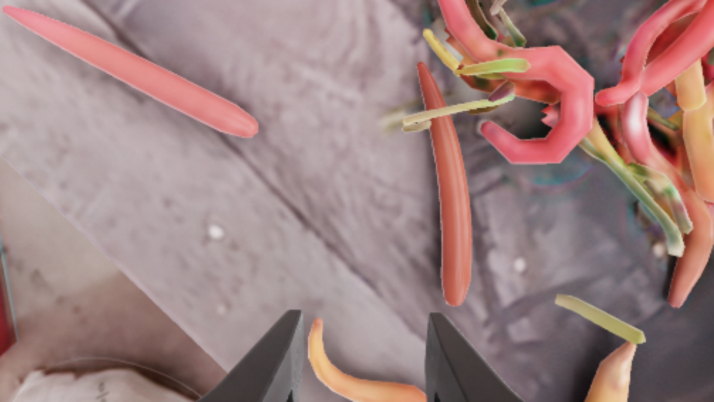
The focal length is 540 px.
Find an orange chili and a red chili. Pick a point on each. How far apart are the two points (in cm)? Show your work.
Orange chili: pixel (381, 394), depth ~ 15.5 cm
Red chili: pixel (452, 252), depth ~ 14.8 cm
Gap across the image ~ 4.6 cm
Depth gap = 15.5 - 14.8 = 0.7 cm
Distance = sqrt(gap across the image**2 + depth gap**2) = sqrt(4.6**2 + 0.7**2) = 4.7 cm
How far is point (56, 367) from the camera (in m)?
0.89
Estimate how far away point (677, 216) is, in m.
0.15
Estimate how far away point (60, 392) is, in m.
0.82
